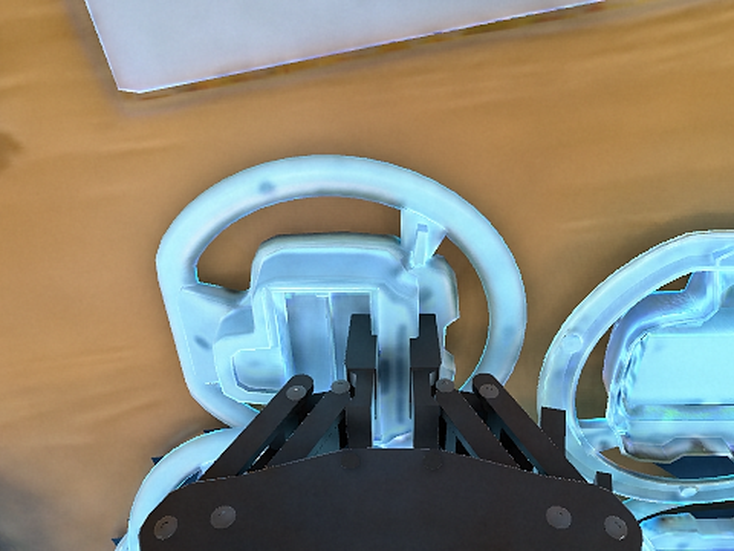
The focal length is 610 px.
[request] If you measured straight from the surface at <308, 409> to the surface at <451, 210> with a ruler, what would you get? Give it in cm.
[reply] roughly 5.9cm
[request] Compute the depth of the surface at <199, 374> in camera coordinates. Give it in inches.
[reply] roughly 7.1in
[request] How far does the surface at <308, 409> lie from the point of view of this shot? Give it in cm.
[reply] roughly 14.2cm
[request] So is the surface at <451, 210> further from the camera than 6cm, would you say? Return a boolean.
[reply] true
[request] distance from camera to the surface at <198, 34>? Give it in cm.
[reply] roughly 12.5cm
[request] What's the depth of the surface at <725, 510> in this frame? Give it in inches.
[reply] roughly 8.4in
